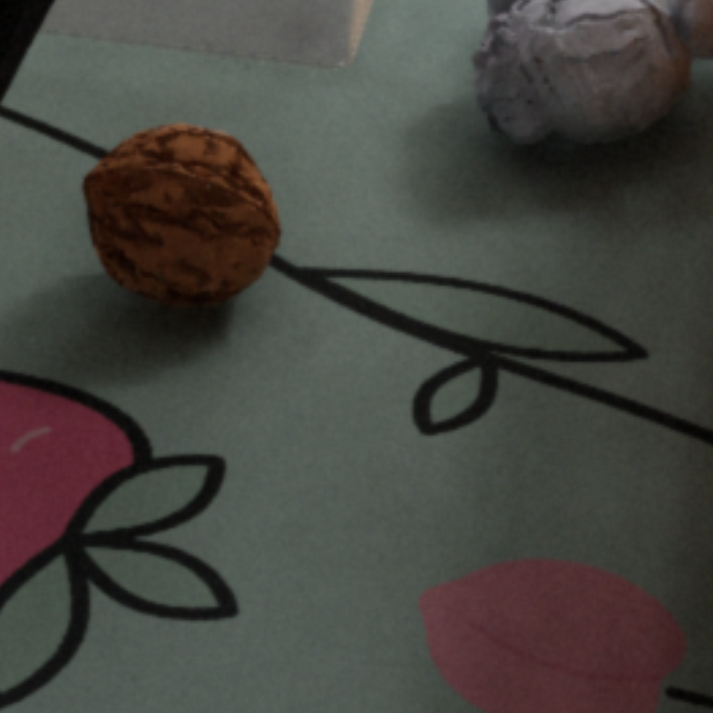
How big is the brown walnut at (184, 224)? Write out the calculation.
Real size ≈ 3.1 cm
Edges: (139, 132), (223, 301)
Apparent size = √((223 - 139)² + (301 - 132)²) = 189 px
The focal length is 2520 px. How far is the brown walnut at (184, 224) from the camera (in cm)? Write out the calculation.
Distance from the camera = focal length · real size / apparent size = 2520 · 3.1 / 189 = 41.3 cm
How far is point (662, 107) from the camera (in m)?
0.456
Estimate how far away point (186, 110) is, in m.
0.470
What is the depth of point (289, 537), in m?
0.369
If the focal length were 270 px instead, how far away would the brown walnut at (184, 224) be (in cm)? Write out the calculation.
Distance from the camera = focal length · real size / apparent size = 270 · 3.1 / 189 = 4.4 cm
